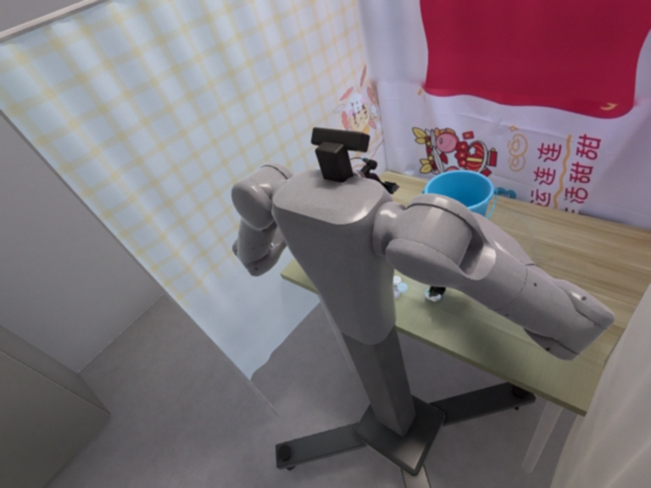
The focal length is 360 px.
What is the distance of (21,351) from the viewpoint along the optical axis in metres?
1.669

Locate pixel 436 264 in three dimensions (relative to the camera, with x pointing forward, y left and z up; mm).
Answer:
(514, -159, -30)

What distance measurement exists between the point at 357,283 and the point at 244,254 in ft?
1.304

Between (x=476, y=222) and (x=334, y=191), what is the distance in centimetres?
23.9

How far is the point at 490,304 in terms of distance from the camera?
57.1 centimetres

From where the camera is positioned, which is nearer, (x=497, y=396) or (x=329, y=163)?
(x=329, y=163)

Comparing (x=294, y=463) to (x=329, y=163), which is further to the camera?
(x=294, y=463)

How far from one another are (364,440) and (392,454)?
0.397 feet

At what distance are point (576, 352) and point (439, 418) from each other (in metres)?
0.931

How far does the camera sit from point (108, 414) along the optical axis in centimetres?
189.1

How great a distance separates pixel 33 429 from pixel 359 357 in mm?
1632

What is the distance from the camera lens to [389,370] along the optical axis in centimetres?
99.4

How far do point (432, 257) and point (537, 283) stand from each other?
0.186 meters

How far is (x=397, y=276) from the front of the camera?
45.99 inches

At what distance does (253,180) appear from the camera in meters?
0.748

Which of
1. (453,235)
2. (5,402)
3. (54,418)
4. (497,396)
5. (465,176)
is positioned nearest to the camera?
(453,235)

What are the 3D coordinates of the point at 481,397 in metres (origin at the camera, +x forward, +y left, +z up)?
(1.417, -0.615, -0.608)

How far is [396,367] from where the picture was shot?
1031 mm

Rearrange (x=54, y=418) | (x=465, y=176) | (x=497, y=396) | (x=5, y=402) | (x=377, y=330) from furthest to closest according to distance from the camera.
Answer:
(x=54, y=418)
(x=5, y=402)
(x=497, y=396)
(x=465, y=176)
(x=377, y=330)

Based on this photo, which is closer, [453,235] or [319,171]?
[453,235]

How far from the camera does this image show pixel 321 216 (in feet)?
1.976

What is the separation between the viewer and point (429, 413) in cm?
140.0

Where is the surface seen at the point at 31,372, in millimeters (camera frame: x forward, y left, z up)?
(1553, 1272, -556)
